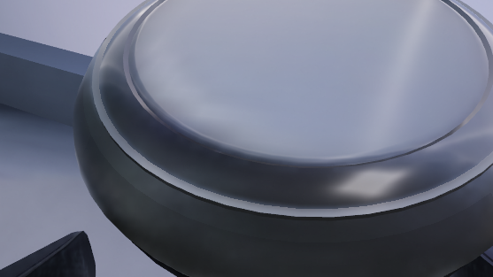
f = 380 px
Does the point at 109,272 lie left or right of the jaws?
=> Left
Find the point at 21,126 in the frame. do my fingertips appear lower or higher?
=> Lower
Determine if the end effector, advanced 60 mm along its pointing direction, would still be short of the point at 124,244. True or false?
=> True
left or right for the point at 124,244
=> Left
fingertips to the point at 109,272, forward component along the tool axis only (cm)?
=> 9.5 cm
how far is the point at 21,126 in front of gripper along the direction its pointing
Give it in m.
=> 0.210 m
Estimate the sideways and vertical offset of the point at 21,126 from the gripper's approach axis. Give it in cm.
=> 20.8 cm left, then 6.8 cm down
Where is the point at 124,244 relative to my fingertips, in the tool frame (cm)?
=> 9.3 cm left, then 10.1 cm down, then 11.1 cm forward
